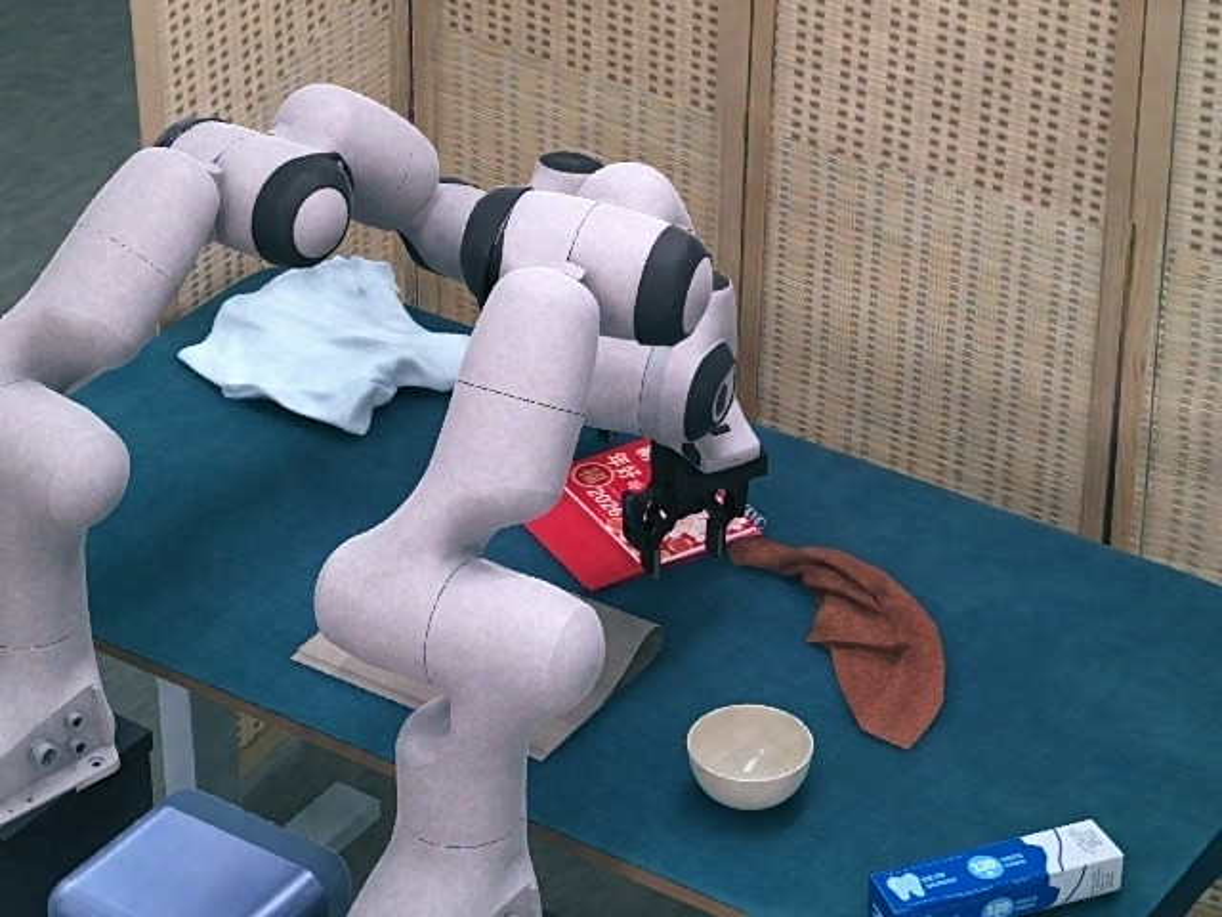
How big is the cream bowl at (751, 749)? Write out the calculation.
Real span: about 11.9 cm
Edge pixels: (689, 757), (811, 757)
Span in pixels = 811 - 689 = 122 px
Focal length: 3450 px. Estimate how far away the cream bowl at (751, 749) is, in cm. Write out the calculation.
Depth = focal length * real span / span in pixels = 3450 * 11.9 / 122 = 336.5 cm
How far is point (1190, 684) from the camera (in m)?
3.383
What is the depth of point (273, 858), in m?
3.102
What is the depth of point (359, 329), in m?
3.864
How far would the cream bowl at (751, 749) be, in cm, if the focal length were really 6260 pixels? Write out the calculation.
Depth = focal length * real span / span in pixels = 6260 * 11.9 / 122 = 610.6 cm
